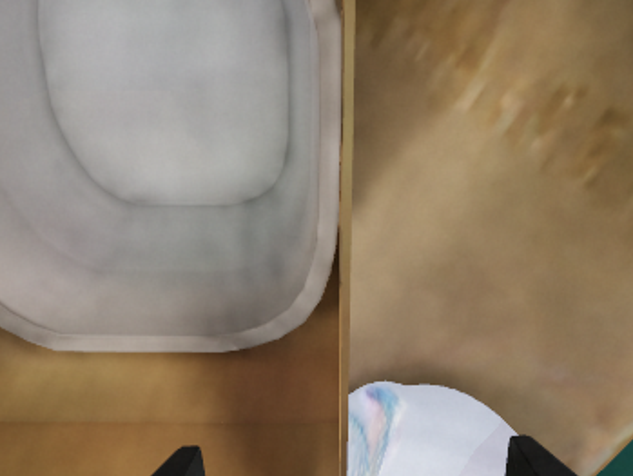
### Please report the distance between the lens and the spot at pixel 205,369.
12.2 in

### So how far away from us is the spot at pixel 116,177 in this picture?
16.0 in

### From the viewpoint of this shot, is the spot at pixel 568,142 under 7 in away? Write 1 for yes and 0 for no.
0

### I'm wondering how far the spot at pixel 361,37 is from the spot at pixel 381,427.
8.5 in

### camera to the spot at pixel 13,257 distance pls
13.3 in

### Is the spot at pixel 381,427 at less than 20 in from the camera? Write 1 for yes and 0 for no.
1

